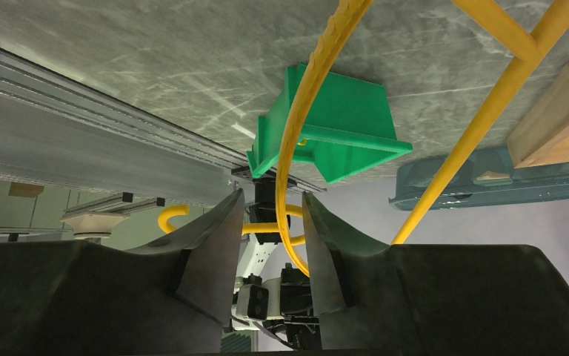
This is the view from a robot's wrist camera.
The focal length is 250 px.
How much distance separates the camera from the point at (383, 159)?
Its depth is about 26.1 centimeters.
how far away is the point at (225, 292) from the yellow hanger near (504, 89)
That's roughly 13.0 centimeters.
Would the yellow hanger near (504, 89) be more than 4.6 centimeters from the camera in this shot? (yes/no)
Yes
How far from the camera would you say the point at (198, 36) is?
Somewhere near 20.0 centimeters.
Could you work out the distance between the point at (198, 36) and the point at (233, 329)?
Straight line: 64.6 centimeters.
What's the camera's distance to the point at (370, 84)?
The point at (370, 84) sits about 25.3 centimeters away.
